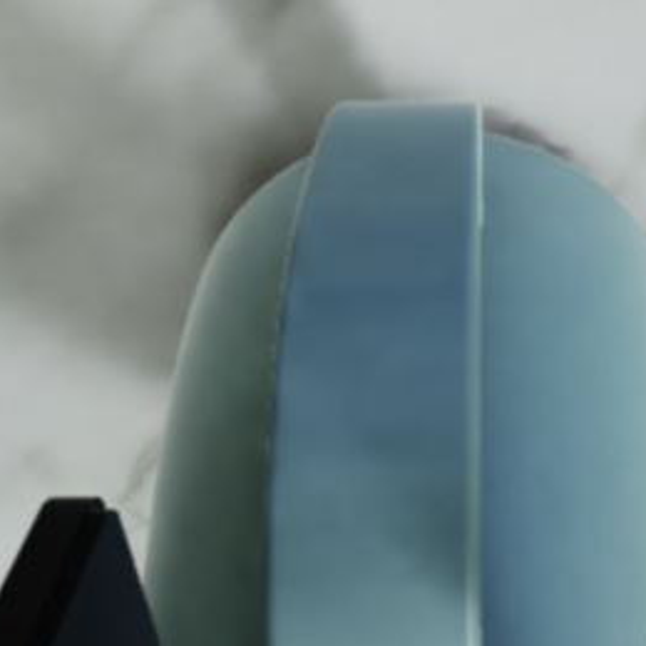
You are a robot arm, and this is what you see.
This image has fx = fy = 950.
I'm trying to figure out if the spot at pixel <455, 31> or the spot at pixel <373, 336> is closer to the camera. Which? The spot at pixel <373, 336>
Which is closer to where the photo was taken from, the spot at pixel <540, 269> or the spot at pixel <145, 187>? The spot at pixel <540, 269>
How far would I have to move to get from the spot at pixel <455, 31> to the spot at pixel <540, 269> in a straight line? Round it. 3 inches
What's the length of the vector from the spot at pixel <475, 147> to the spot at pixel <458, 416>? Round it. 2 inches
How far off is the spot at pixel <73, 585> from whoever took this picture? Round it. 4 inches
